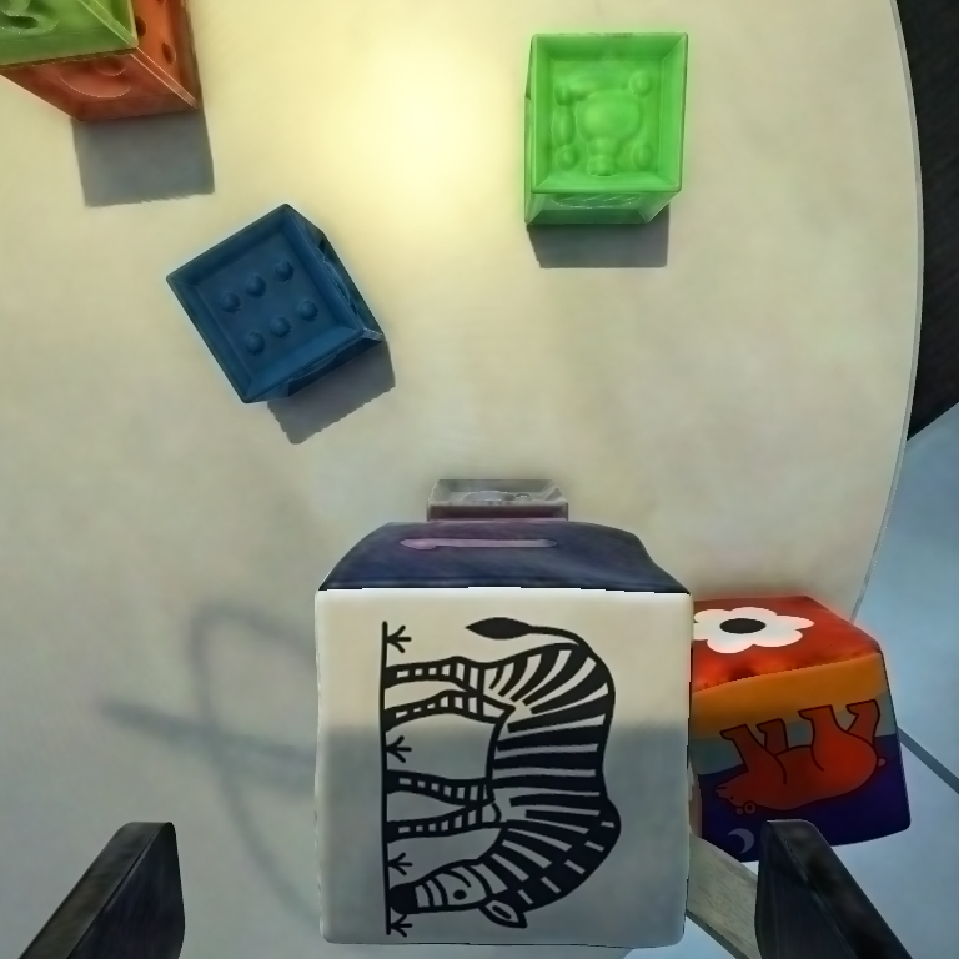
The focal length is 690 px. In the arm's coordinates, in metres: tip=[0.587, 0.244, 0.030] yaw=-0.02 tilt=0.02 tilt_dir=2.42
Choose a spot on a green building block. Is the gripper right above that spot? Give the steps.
Green building block: pixel (636, 93)
Spot straight below the gripper: (471, 747)
Offset right in the image ≈ 0.056 m
Offset up in the image ≈ 0.173 m
Image right, in the arm's axes = (cos(yaw), sin(yaw)) = (cos(-0.02), sin(-0.02)) = (1.000, -0.020)
Image up, in the arm's axes = (-sin(yaw), cos(yaw)) = (0.020, 1.000)
Move = offset right × image right + offset up × image up = 0.056 × (1.000, -0.020) + 0.173 × (0.020, 1.000) = (0.059, 0.172) m
New position = tip + move = (0.587, 0.244) + (0.059, 0.172) = (0.646, 0.416) m
Distance to move = √(0.059² + 0.172²) = 0.182 m
Lined up (within 0.02 m)? 0.182 ≥ 0.02, so no
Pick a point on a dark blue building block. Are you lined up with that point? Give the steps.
Dark blue building block: pixel (309, 307)
Spot straight below the gripper: (471, 747)
Offset right in the image ≈ -0.065 m
Offset up in the image ≈ 0.097 m
Image right, in the arm's axes = (cos(yaw), sin(yaw)) = (cos(-0.02), sin(-0.02)) = (1.000, -0.020)
Image up, in the arm's axes = (-sin(yaw), cos(yaw)) = (0.020, 1.000)
Move = offset right × image right + offset up × image up = -0.065 × (1.000, -0.020) + 0.097 × (0.020, 1.000) = (-0.063, 0.098) m
New position = tip + move = (0.587, 0.244) + (-0.063, 0.098) = (0.524, 0.342) m
Distance to move = √((-0.063)² + 0.098²) = 0.117 m
Lined up (within 0.02 m)? 0.117 ≥ 0.02, so no
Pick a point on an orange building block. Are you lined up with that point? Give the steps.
Orange building block: pixel (172, 78)
Spot straight below the gripper: (471, 747)
Offset right in the image ≈ -0.127 m
Offset up in the image ≈ 0.193 m
Image right, in the arm's axes = (cos(yaw), sin(yaw)) = (cos(-0.02), sin(-0.02)) = (1.000, -0.020)
Image up, in the arm's axes = (-sin(yaw), cos(yaw)) = (0.020, 1.000)
Move = offset right × image right + offset up × image up = -0.127 × (1.000, -0.020) + 0.193 × (0.020, 1.000) = (-0.123, 0.196) m
New position = tip + move = (0.587, 0.244) + (-0.123, 0.196) = (0.464, 0.440) m
Distance to move = √((-0.123)² + 0.196²) = 0.231 m
Lined up (within 0.02 m)? 0.231 ≥ 0.02, so no
